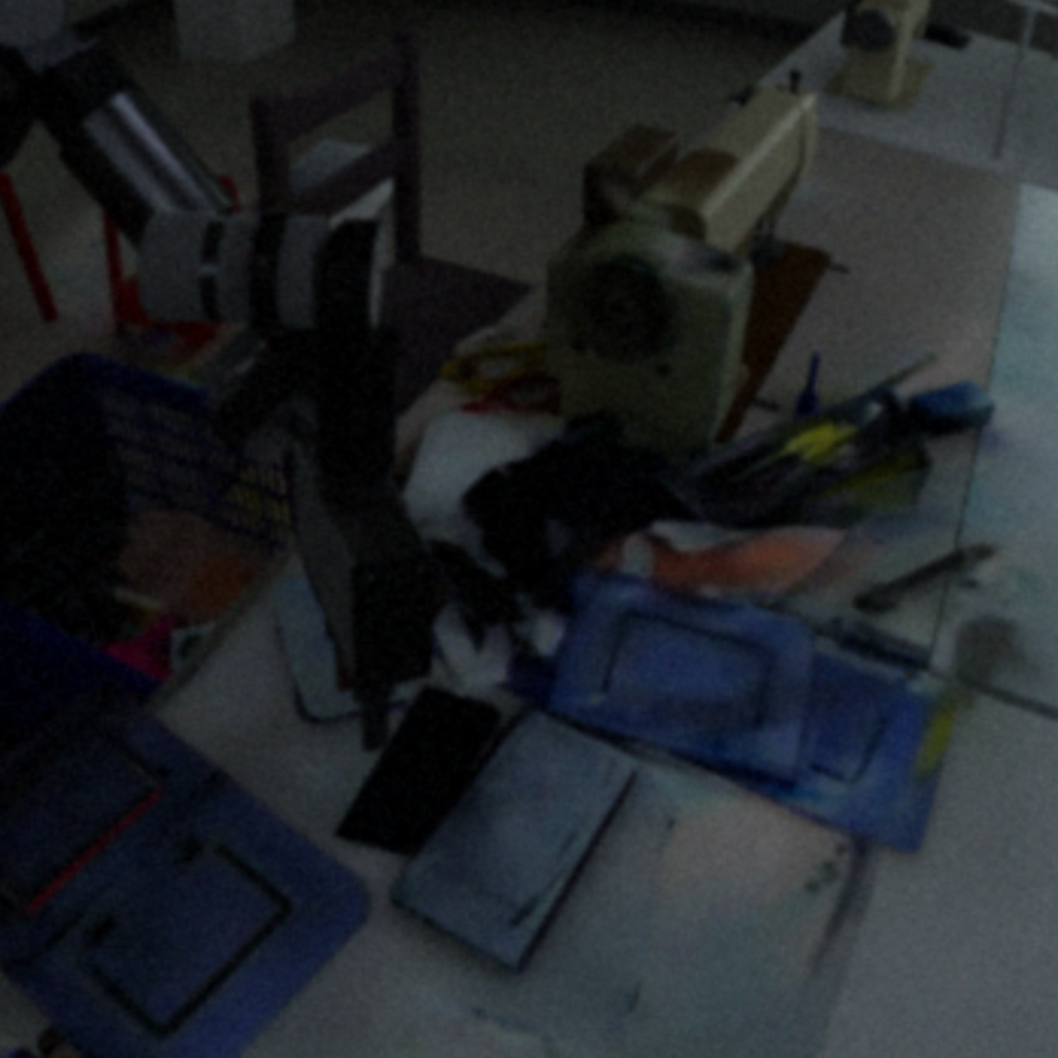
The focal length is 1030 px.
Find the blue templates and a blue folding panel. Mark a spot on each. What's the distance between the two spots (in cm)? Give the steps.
Blue templates: at (630, 679), depth ≈ 74.2 cm
Blue folding panel: at (171, 904), depth ≈ 59.4 cm
Difference across the image ≈ 32.2 cm
Depth difference = 74.2 - 59.4 = 14.8 cm
Total distance = √(difference across the image² + depth difference²) = √(32.2² + 14.8²) = 35.4 cm
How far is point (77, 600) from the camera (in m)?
1.168
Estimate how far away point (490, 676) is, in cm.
74.7
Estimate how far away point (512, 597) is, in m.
0.769
